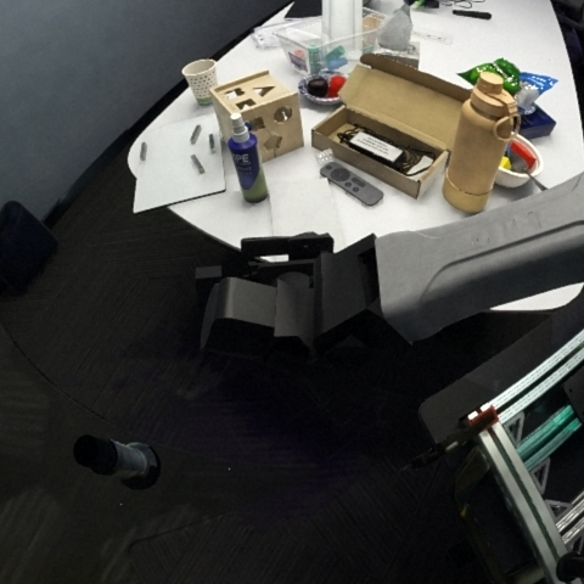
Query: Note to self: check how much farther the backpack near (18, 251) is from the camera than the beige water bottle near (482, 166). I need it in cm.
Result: 93.2
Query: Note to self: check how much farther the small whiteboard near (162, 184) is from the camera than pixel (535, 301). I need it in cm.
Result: 20.9
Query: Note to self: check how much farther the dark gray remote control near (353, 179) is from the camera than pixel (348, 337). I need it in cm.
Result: 47.1
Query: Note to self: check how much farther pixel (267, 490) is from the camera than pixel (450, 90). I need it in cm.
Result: 45.9
